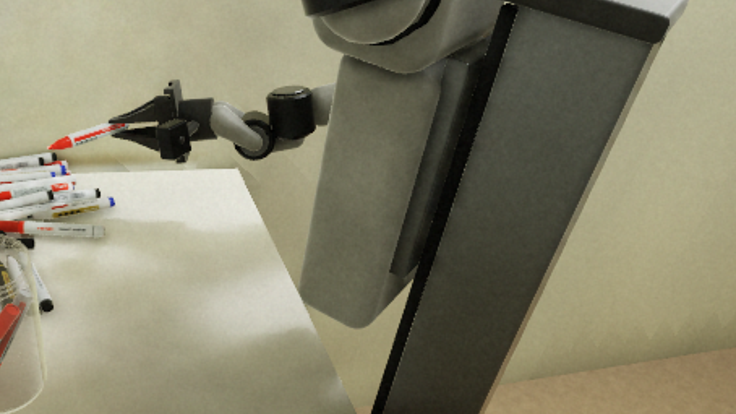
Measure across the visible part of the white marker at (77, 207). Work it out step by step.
Physical size: about 13.0 cm
Endpoints: (27, 217), (115, 201)
Size in the image = sqrt((115 - 27)^2 + (217 - 201)^2) = 89 px
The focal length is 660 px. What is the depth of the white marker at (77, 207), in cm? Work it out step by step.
Depth = focal length * physical size / size in the image = 660 * 13.0 / 89 = 96.4 cm
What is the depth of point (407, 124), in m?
0.554
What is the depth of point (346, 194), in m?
0.620
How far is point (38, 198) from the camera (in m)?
0.983
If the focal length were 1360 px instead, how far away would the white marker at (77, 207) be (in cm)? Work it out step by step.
Depth = focal length * physical size / size in the image = 1360 * 13.0 / 89 = 198.7 cm
